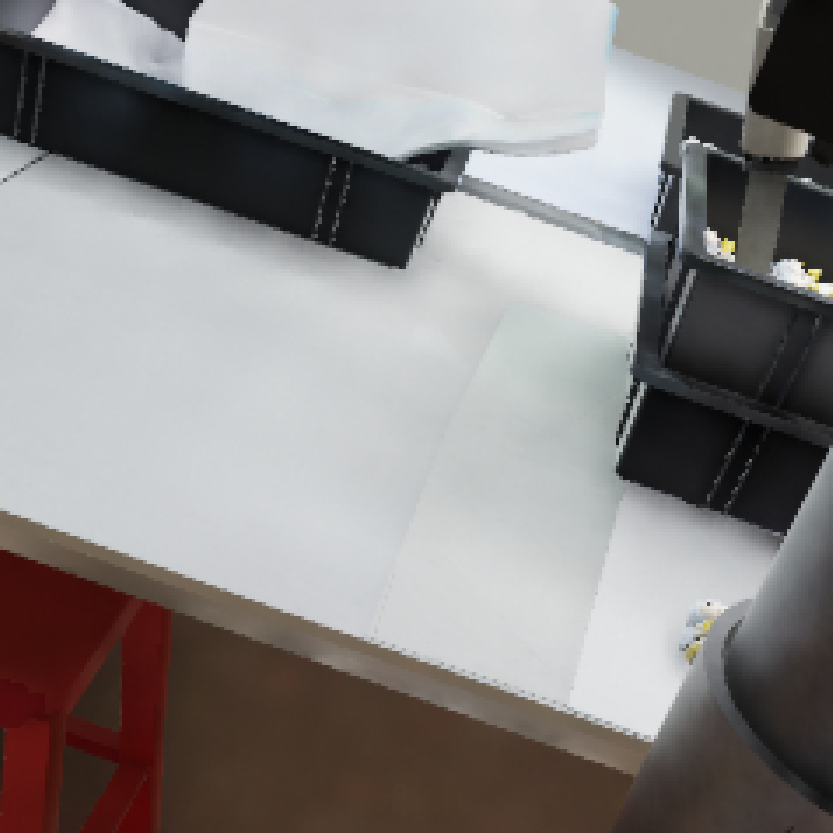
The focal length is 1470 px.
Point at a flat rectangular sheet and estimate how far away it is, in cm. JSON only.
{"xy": [484, 509], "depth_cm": 96.6}
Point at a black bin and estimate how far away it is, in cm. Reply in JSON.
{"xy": [43, 78], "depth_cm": 120.8}
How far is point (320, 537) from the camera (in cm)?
88.3
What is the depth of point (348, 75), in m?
1.37
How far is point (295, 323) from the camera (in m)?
1.11
